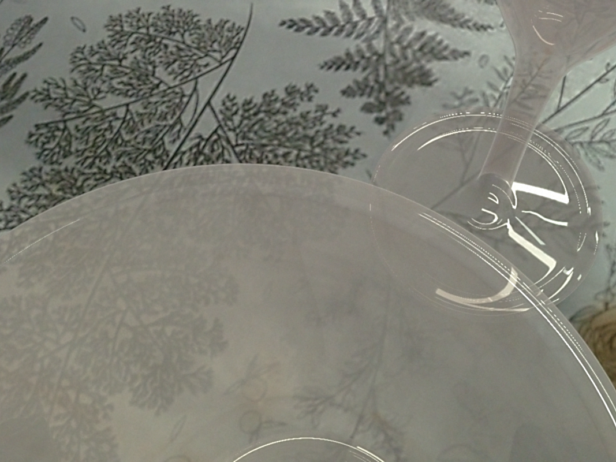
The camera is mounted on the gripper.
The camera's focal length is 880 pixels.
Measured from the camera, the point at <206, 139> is 0.27 meters away.
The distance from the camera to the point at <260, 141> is 0.27 meters.
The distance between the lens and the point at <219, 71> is 0.28 meters.
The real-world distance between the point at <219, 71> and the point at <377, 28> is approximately 0.05 meters.
